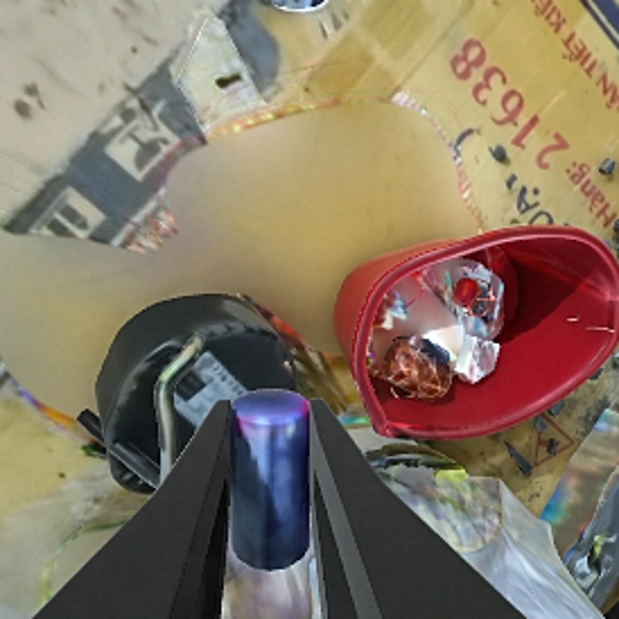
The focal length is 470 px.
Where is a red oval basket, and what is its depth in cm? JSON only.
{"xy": [565, 276], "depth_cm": 35.0}
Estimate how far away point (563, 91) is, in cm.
39.3
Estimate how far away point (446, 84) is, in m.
0.365
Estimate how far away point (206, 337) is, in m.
0.252
